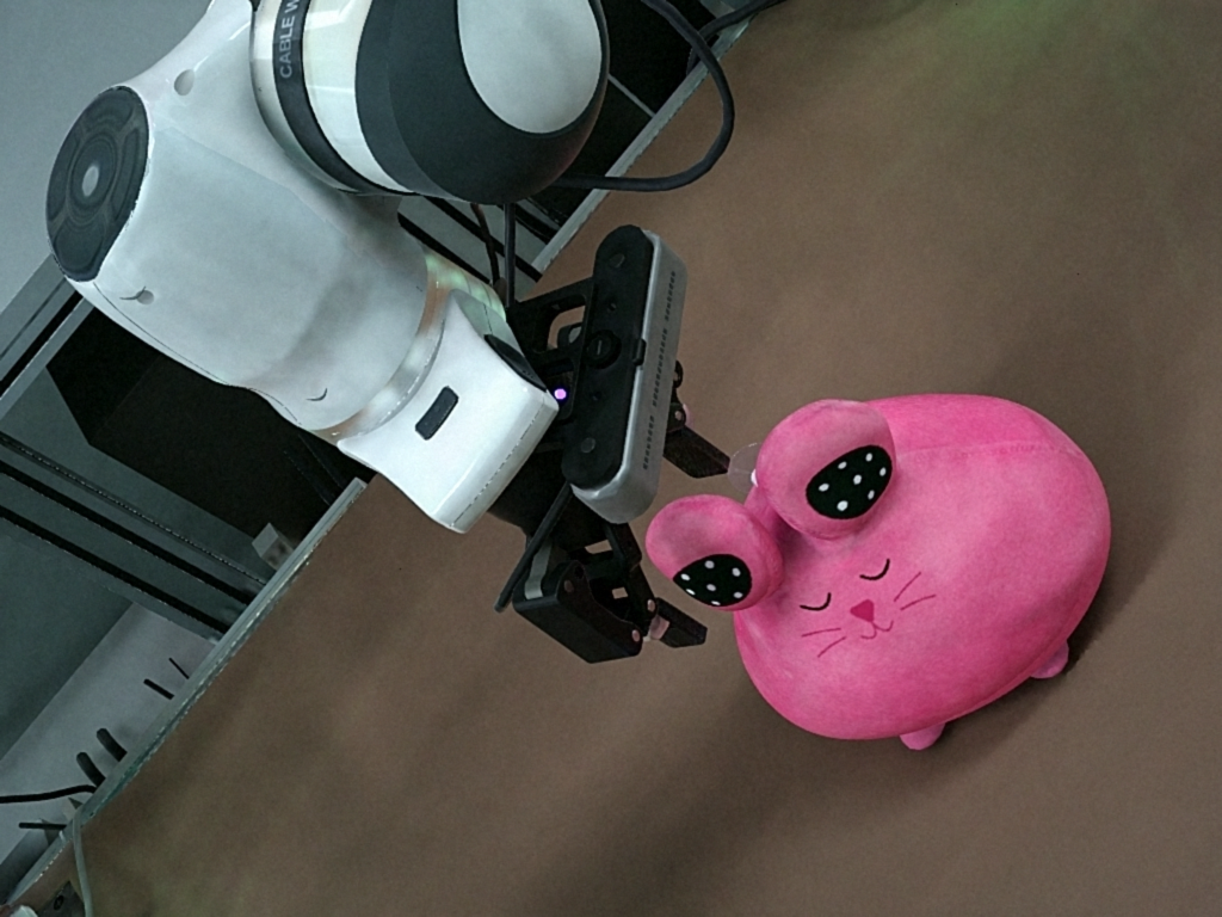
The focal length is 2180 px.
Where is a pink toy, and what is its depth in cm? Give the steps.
Position in the image: (895, 535)
Opposite edges: (750, 675), (1064, 433)
Apparent size = √((1064 − 750)² + (675 − 433)²) = 396 px
Actual size ≈ 19.2 cm
Distance from the camera = focal length × actual size ÷ apparent size = 2180 × 19.2 ÷ 396 = 105.7 cm
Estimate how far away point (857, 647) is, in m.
1.01
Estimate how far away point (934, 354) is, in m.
1.21
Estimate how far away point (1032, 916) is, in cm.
100.7
